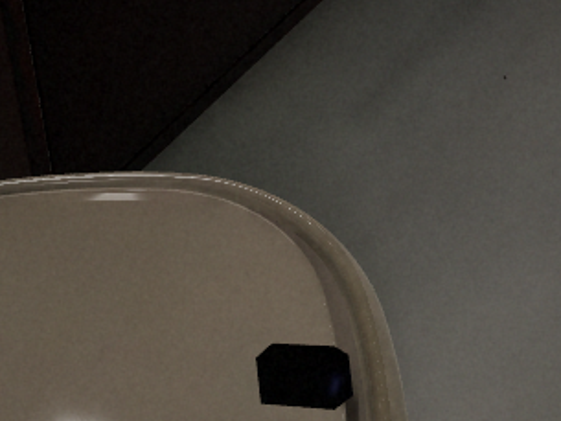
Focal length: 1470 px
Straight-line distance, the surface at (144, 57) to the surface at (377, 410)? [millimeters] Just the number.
247

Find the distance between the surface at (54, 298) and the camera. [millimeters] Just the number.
302

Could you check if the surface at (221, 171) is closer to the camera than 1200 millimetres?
Yes

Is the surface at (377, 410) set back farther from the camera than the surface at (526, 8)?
No

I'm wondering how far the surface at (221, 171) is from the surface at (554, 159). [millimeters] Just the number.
120

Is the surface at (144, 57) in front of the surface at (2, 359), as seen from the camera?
No

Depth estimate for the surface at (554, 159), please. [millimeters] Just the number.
534

